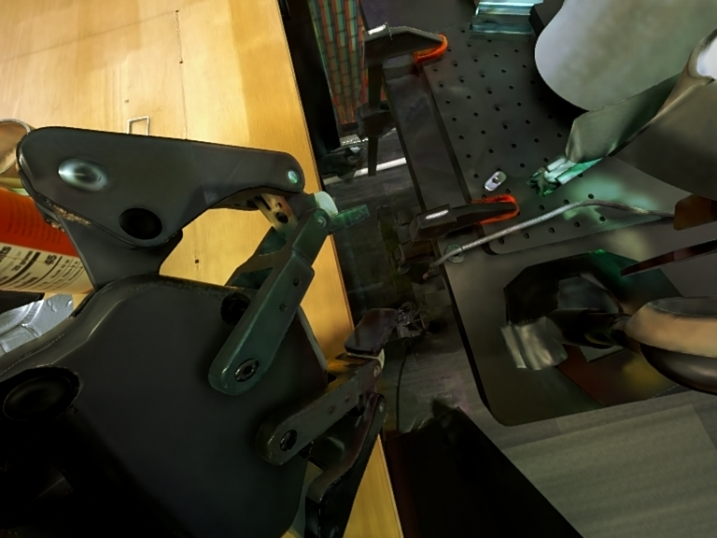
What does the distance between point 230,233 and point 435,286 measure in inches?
38.57

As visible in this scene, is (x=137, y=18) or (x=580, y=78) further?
(x=137, y=18)

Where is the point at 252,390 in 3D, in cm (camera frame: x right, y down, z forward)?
(-3.0, 3.5, 6.0)

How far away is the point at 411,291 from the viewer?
1.051m

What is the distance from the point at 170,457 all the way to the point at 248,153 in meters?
0.076

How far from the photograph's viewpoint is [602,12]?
167 mm

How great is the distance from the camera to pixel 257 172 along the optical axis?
0.206 feet

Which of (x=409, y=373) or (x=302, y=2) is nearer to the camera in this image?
(x=302, y=2)

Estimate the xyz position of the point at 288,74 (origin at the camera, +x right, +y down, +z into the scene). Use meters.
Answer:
(-0.090, -0.248, 0.270)

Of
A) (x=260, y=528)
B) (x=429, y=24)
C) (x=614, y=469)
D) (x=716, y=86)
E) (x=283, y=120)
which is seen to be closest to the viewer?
(x=260, y=528)

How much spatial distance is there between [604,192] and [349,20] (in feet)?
3.179

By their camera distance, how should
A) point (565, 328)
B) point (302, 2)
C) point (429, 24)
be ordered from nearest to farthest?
point (565, 328)
point (429, 24)
point (302, 2)

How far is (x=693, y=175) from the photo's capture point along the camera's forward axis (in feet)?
0.288

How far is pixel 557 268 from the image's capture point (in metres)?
0.211

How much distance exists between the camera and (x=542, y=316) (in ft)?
0.664

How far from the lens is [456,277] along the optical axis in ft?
0.722

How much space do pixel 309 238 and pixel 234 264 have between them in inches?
7.08

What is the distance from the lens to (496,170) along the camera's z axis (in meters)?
0.229

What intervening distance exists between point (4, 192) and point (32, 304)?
15.0 centimetres

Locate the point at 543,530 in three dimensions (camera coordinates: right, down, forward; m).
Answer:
(0.361, 0.508, 0.413)

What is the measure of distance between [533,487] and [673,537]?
97.9cm

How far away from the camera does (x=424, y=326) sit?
3.321 ft

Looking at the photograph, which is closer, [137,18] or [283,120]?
[283,120]
